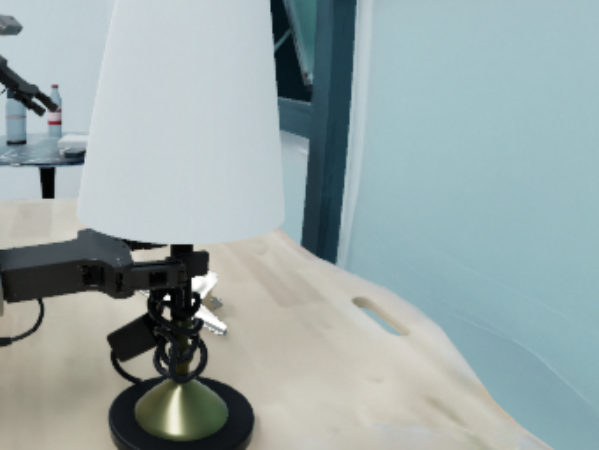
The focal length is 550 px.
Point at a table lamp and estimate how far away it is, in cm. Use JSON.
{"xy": [180, 88], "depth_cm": 34.0}
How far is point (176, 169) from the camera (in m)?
0.342
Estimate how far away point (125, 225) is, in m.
0.348
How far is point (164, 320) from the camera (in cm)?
43.2
